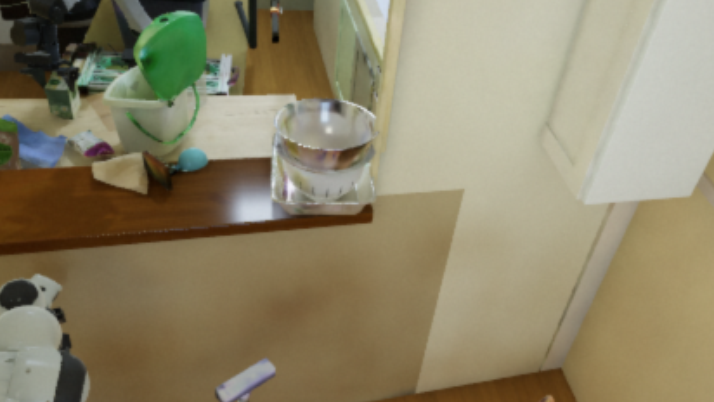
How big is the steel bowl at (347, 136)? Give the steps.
Physical size: about 25.4 cm
Edge pixels: (279, 135), (377, 135)
Size in the image = 377 - 279 = 98 px
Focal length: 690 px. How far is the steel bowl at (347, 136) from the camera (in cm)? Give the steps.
Distance = focal length * physical size / size in the image = 690 * 25.4 / 98 = 178.8 cm
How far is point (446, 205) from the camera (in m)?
2.035
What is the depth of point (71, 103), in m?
2.137
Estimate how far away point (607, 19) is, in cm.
162.7
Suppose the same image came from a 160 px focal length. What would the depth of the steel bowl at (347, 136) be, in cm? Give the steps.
Distance = focal length * physical size / size in the image = 160 * 25.4 / 98 = 41.5 cm
